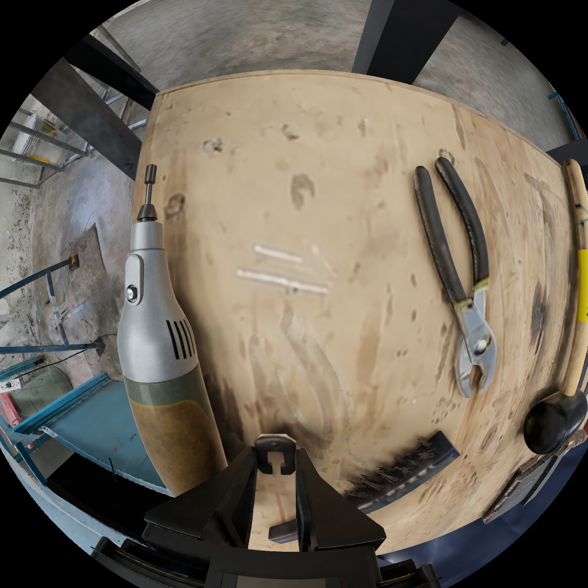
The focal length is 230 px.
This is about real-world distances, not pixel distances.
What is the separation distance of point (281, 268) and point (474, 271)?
0.380 feet

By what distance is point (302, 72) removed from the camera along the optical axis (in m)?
0.099

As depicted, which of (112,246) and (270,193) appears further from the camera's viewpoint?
(112,246)

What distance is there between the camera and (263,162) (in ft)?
0.354

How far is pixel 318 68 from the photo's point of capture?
65.7 cm

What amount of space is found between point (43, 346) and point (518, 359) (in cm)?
124.3

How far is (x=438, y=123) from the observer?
0.331 ft

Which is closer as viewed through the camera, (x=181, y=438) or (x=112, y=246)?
(x=181, y=438)

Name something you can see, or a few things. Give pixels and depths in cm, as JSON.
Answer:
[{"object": "black handled pliers", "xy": [471, 345], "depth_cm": 10.8}, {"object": "small slotted metal bracket", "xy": [289, 465], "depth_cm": 11.0}, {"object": "black brush", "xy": [401, 480], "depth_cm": 11.2}]

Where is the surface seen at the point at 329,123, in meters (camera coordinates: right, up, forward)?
(0.020, 0.097, 0.104)

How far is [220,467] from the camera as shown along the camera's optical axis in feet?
0.333

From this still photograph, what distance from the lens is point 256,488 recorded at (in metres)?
0.136

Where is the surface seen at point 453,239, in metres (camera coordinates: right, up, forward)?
(0.095, 0.033, 0.111)

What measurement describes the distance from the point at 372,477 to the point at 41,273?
124.1 centimetres

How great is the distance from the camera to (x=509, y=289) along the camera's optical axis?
0.114m

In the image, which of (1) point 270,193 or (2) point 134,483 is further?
(2) point 134,483

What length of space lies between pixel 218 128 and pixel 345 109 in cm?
7.6

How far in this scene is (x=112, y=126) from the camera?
0.097 metres
